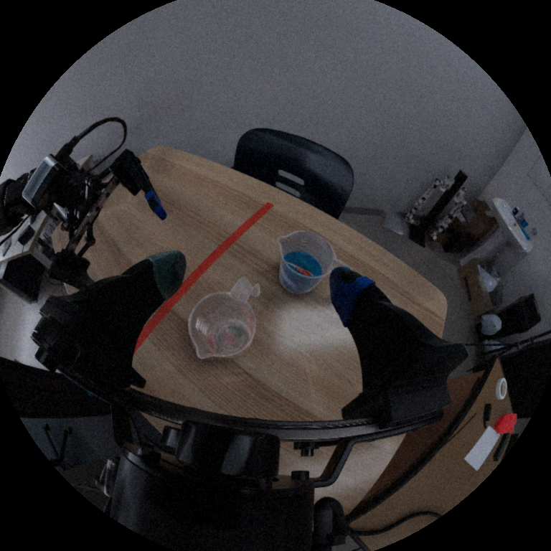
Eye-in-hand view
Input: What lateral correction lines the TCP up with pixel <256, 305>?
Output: left by 3.2 cm
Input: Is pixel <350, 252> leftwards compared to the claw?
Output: no
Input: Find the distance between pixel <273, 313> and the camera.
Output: roughly 35.9 cm
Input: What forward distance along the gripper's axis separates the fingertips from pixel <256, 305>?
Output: roughly 14.3 cm
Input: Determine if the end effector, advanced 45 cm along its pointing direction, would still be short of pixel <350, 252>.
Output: no
